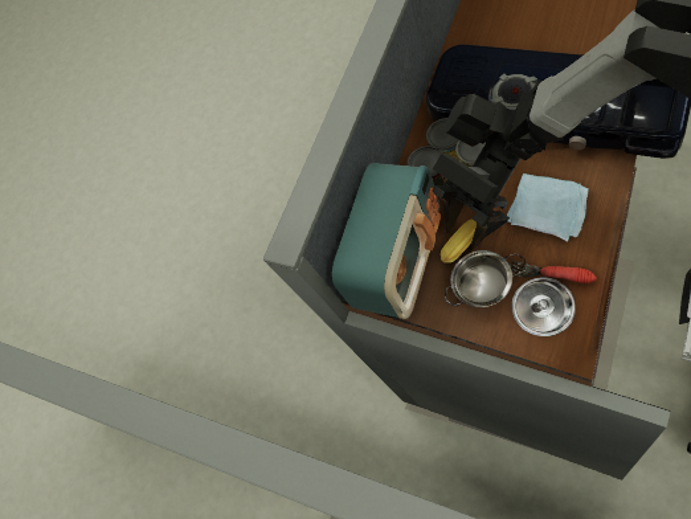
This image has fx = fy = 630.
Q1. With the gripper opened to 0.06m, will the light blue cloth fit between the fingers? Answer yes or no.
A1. no

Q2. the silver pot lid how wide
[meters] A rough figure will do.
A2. about 0.09m

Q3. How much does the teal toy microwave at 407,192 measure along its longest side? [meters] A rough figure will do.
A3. about 0.23m

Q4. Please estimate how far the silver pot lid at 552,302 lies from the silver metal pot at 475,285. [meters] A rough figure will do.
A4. about 0.12m

